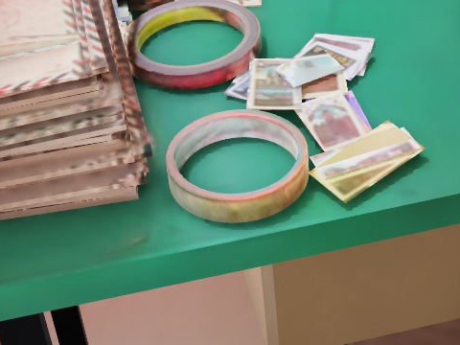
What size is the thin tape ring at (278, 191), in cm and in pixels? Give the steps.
Actual size ≈ 8.4 cm
Opposite edges: (167, 172), (308, 159)
Size in pixels = √((308 − 167)² + (172 − 159)²) = 142 px
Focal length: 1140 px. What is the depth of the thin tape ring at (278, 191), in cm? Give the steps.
Depth = focal length × actual size / size in pixels = 1140 × 8.4 / 142 = 67.4 cm
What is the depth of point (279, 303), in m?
1.454
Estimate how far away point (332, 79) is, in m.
0.761
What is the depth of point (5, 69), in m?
0.599
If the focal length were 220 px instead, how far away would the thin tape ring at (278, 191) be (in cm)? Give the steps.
Depth = focal length × actual size / size in pixels = 220 × 8.4 / 142 = 13.0 cm
